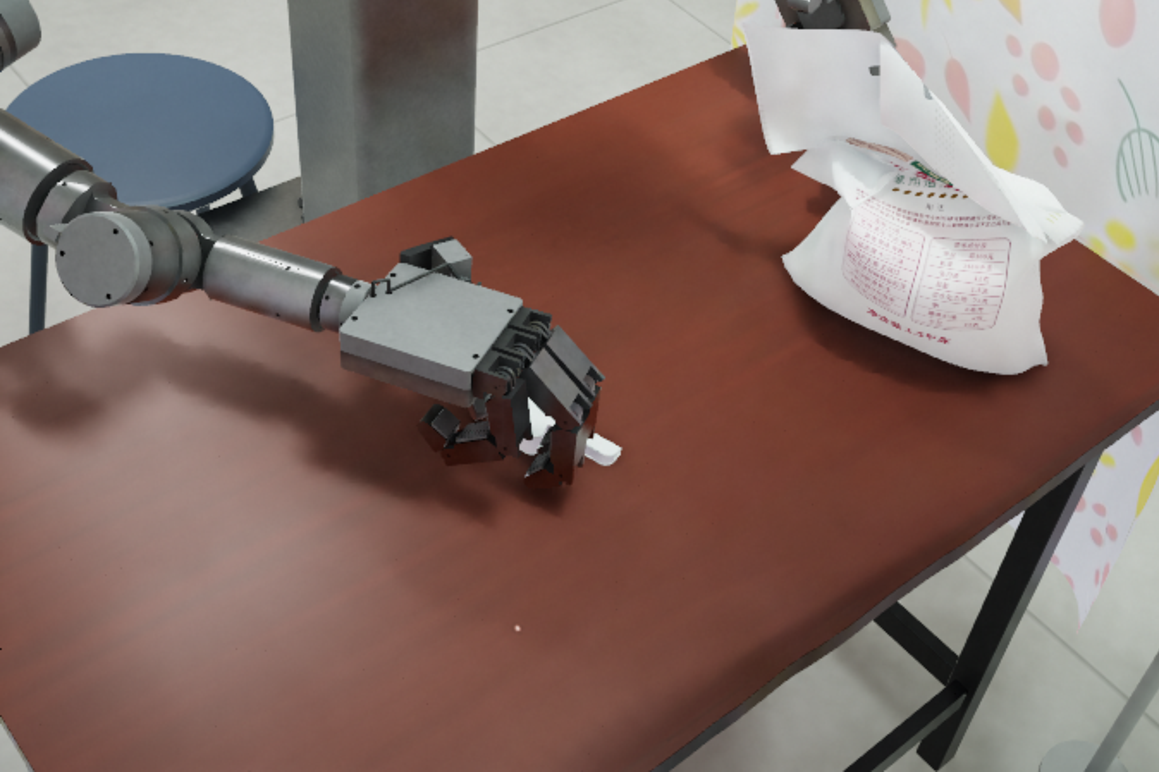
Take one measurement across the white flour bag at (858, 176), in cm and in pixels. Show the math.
Real size ≈ 34.0 cm
Endpoints: (753, 79), (1045, 350)
Size in pixels = √((1045 - 753)² + (350 - 79)²) = 398 px
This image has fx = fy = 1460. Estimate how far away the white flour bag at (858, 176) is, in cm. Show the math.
Depth = focal length × real size / size in pixels = 1460 × 34.0 / 398 = 124.7 cm
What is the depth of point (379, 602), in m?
1.032
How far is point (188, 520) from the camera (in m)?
1.064
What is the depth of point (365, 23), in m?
1.324
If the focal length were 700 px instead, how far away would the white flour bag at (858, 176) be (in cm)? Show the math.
Depth = focal length × real size / size in pixels = 700 × 34.0 / 398 = 59.8 cm
